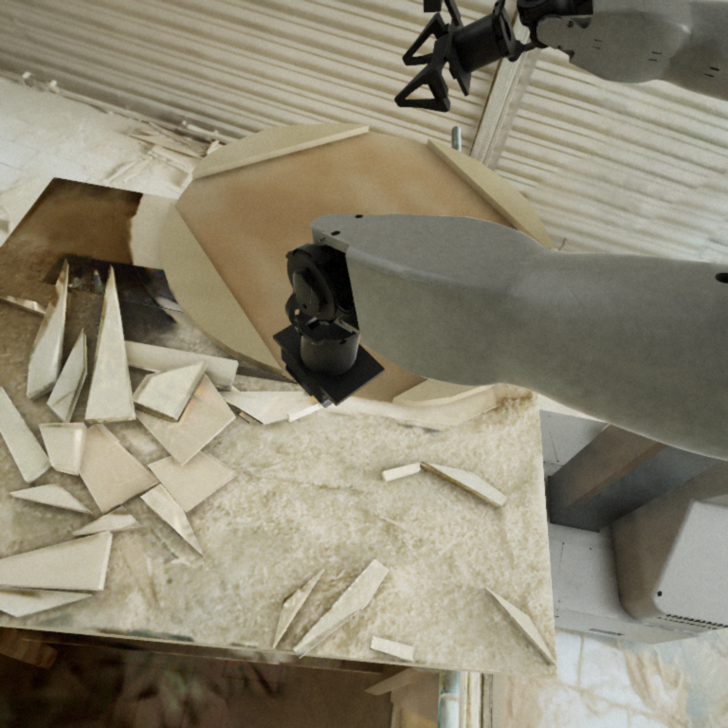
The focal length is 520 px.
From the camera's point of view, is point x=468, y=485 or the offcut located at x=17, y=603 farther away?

point x=468, y=485

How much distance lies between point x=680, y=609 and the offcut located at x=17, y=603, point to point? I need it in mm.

1160 millimetres

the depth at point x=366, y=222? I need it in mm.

399 millimetres

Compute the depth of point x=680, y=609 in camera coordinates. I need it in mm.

1068 millimetres

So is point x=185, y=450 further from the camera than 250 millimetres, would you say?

yes

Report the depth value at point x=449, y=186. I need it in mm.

947 millimetres

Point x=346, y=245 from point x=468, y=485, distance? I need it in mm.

362 millimetres

